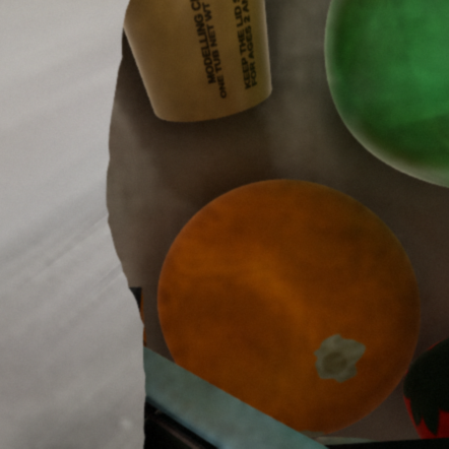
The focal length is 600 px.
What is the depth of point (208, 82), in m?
0.162
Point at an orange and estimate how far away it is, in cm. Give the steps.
Pixel: (281, 270)
Edge pixels: (178, 233), (410, 362)
Span in the image = √((410 - 178)² + (362 - 233)²) = 265 px
True span ≈ 6.9 cm
Distance = focal length · true span / span in the image = 600 · 6.9 / 265 = 15.6 cm
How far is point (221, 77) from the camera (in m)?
0.162
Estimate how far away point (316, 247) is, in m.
0.146
